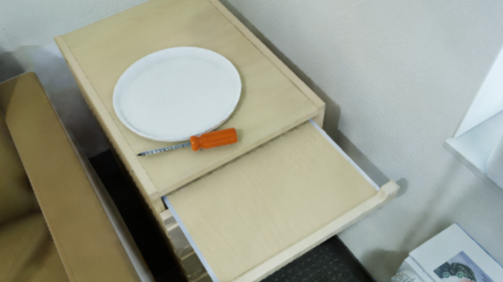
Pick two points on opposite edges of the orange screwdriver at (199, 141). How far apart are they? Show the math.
True span ≈ 18.9 cm
Edges: (137, 154), (236, 134)
Span in the image = √((236 − 137)² + (154 − 134)²) = 101 px
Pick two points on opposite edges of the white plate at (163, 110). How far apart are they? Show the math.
True span ≈ 26.3 cm
Edges: (113, 94), (240, 94)
Span in the image = 240 − 113 = 127 px
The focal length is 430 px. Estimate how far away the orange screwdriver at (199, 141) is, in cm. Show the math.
Depth = focal length × true span / span in the image = 430 × 18.9 / 101 = 80.5 cm
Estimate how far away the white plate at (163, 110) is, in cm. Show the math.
Depth = focal length × true span / span in the image = 430 × 26.3 / 127 = 89.0 cm
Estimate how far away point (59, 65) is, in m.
1.279
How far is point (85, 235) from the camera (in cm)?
76.3
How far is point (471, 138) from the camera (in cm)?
73.7
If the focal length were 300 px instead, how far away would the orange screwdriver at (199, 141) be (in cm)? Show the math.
Depth = focal length × true span / span in the image = 300 × 18.9 / 101 = 56.1 cm
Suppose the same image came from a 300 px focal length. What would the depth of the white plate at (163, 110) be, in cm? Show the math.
Depth = focal length × true span / span in the image = 300 × 26.3 / 127 = 62.1 cm
